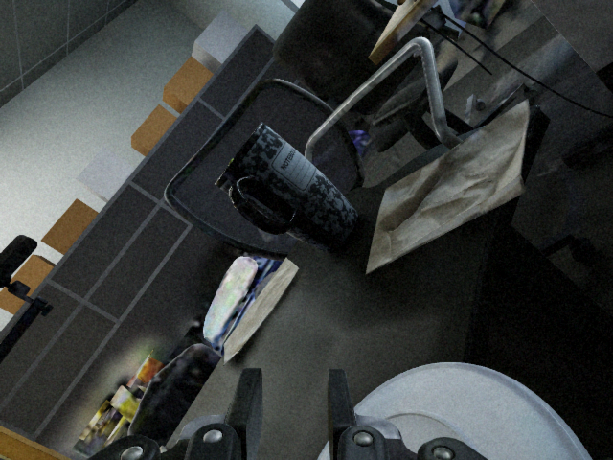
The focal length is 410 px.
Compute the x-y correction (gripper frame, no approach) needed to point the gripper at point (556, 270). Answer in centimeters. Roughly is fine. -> 26 to the right / 2 down
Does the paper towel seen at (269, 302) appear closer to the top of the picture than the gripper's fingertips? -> yes
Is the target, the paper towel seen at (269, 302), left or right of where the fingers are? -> left
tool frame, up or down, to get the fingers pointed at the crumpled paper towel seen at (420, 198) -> up
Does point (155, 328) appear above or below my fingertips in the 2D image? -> above
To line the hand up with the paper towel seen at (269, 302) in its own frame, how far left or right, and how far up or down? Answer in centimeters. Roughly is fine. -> 5 to the left / 10 down
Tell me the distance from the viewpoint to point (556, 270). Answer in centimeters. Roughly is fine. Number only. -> 42
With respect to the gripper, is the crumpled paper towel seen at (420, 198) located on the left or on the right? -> right
